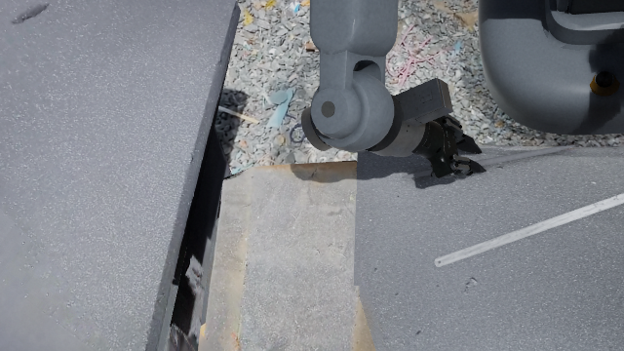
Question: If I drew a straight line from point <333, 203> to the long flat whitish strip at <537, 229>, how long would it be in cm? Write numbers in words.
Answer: Twenty-nine centimetres

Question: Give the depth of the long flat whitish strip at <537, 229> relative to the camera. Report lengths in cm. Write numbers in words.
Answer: One hundred sixteen centimetres

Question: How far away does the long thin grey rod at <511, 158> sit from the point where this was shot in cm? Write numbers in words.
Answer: One hundred nineteen centimetres

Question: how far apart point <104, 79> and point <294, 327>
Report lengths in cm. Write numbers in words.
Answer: Seventy-five centimetres

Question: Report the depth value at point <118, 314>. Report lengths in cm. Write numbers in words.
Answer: One hundred forty-seven centimetres

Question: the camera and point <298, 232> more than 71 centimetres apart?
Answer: Yes

